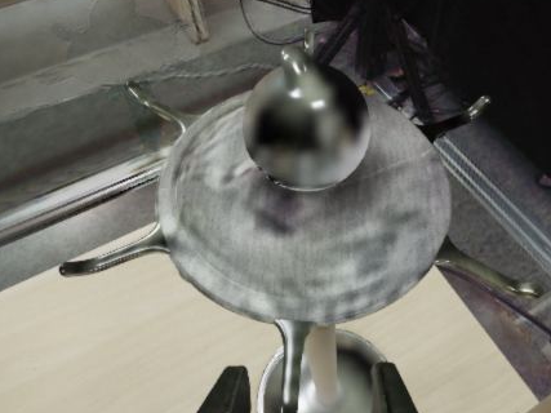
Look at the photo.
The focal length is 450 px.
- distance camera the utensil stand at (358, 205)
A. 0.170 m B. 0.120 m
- B
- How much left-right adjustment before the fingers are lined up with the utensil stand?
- right: 0.012 m
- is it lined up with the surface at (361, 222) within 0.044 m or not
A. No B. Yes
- B
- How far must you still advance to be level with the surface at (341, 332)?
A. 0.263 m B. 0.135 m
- A
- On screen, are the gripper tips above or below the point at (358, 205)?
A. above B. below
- B
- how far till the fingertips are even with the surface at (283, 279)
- 0.017 m
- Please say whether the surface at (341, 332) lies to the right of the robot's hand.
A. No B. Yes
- B
